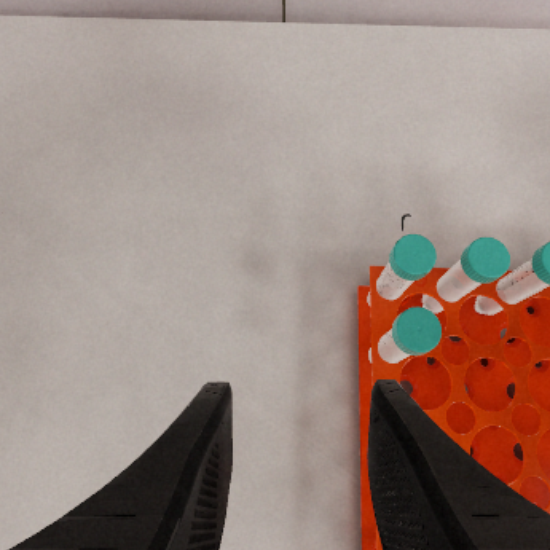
### Depth of the green capped test tube seen at column 459, row 284 from the viewer? Reply in plain English.
The depth is 267 mm.

### Need the farther of pixel column 286, row 16 and pixel column 310, row 467 from the camera. Reply in plain English.
Pixel column 286, row 16.

### Tell me which of pixel column 208, row 220 and pixel column 208, row 19 is more distant from the lens. Reply in plain English.
Pixel column 208, row 19, it's more distant.

### Is pixel column 343, row 546 at a shallower depth than pixel column 440, row 450?
No.

### distance from pixel column 286, row 16 to the green capped test tube seen at column 459, row 284? Reply in plain English.
~309 mm

### How far off is pixel column 440, row 450 from pixel column 208, row 220? Reply in plain English.
roughly 308 mm

